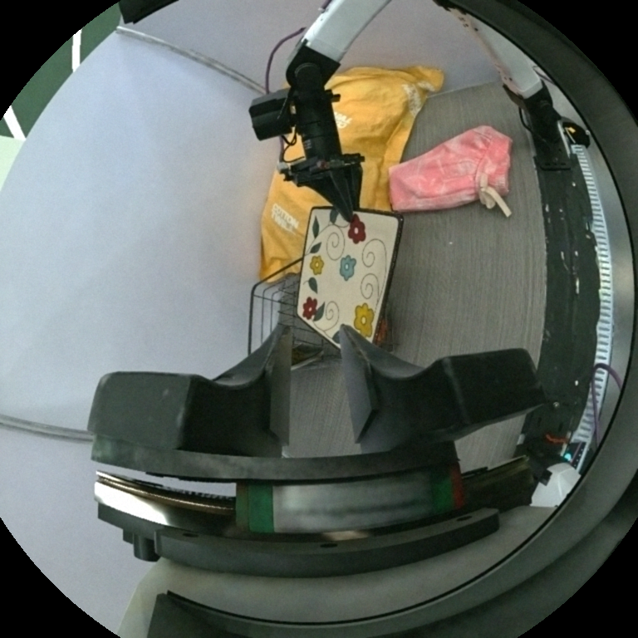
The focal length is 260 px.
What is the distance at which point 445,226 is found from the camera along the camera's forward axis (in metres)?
0.46

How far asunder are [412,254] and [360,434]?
483mm

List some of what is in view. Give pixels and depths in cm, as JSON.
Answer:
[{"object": "square plate", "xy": [357, 281], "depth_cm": 36.4}, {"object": "pink cloth", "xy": [420, 182], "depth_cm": 47.4}]

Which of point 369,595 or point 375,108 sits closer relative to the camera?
point 369,595

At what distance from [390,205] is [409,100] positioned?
1.150 feet

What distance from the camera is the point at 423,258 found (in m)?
0.49

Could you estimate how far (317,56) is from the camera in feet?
0.66

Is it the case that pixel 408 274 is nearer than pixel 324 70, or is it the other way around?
pixel 324 70

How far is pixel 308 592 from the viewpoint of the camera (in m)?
0.02

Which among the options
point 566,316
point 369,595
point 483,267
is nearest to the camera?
point 369,595

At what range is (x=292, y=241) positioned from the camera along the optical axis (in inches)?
26.79

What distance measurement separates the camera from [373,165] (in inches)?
21.35

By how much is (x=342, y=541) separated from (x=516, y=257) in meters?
0.49

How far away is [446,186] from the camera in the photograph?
0.42 metres

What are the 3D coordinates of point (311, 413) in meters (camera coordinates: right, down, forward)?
(-0.020, 0.244, 0.639)

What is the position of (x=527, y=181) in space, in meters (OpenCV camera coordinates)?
(0.403, -0.265, 0.333)

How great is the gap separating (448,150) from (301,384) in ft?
2.24

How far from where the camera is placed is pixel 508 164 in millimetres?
345
